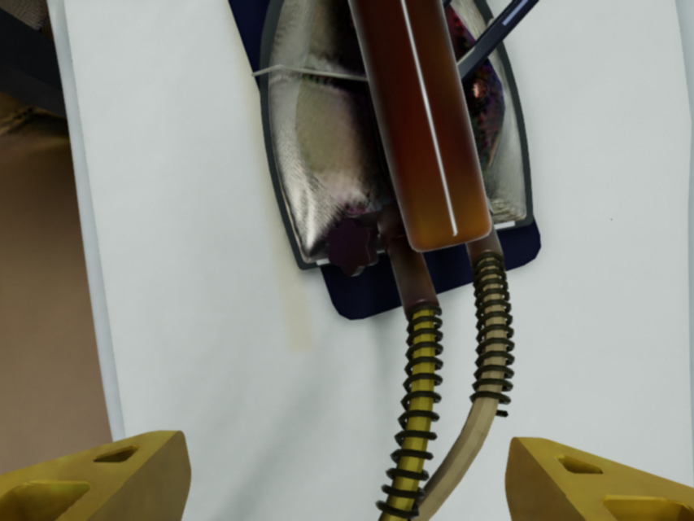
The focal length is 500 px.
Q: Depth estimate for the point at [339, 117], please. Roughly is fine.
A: In camera coordinates, the point at [339, 117] has a depth of 21 centimetres.
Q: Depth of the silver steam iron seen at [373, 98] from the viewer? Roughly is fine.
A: The z-distance from the camera to the silver steam iron seen at [373, 98] is 17 centimetres.
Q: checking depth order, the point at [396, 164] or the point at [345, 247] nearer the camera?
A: Looking at the point at [396, 164] and the point at [345, 247], what sits nearer the lens is the point at [396, 164].
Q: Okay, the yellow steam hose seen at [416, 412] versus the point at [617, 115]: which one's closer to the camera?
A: From the camera's viewpoint, the closer of the yellow steam hose seen at [416, 412] and the point at [617, 115] is the yellow steam hose seen at [416, 412].
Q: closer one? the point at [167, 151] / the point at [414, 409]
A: The point at [167, 151] and the point at [414, 409] differ in depth, and the closer of them is the point at [414, 409].
